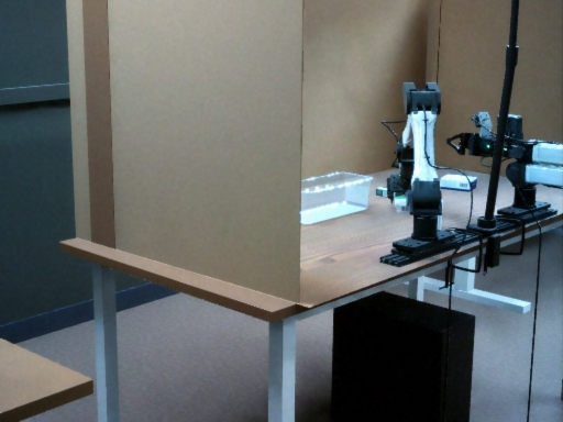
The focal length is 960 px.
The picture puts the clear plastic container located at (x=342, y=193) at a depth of 2.9 m.
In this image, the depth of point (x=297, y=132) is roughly 2.0 m.
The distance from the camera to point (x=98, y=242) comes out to 2.6 m.
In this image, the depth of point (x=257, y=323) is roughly 4.1 m.
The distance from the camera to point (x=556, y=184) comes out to 2.7 m.
